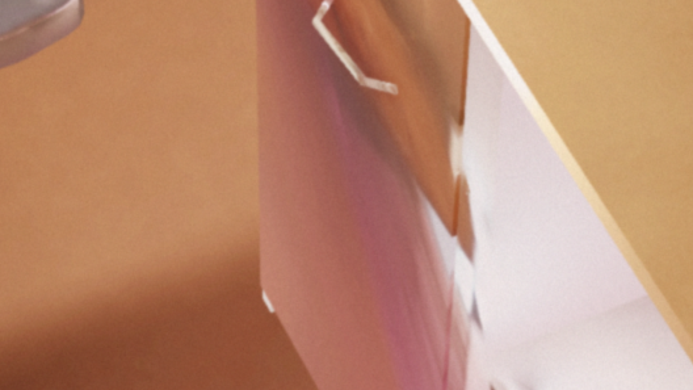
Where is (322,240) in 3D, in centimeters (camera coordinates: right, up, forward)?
(-2.0, -3.7, 255.9)

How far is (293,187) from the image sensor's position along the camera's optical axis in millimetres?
2586

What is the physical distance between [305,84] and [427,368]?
24.1cm

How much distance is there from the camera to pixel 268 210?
2687 mm

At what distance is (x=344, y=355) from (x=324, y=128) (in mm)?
254

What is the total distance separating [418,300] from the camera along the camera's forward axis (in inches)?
93.08

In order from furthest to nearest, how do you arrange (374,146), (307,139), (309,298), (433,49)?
(309,298), (307,139), (374,146), (433,49)

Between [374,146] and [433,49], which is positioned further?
[374,146]

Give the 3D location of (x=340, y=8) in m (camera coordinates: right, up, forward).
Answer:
(-0.004, 0.135, 2.297)

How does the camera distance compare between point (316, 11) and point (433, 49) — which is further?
point (316, 11)

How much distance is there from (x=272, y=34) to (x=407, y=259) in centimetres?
24.4

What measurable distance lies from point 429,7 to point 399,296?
14.16 inches

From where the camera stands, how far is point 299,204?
2.58 m

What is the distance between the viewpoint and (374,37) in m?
2.24

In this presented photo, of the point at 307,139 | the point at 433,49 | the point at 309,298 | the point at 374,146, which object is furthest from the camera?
the point at 309,298

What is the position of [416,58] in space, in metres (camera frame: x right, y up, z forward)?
(0.048, 0.093, 2.171)

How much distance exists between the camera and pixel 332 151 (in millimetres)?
2443

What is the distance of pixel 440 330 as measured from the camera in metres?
2.34

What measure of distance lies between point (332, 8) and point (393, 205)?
0.15 m

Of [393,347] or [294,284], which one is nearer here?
[393,347]

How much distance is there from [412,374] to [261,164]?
29.3 cm

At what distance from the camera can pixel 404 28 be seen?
7.130ft

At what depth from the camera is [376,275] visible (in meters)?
2.45
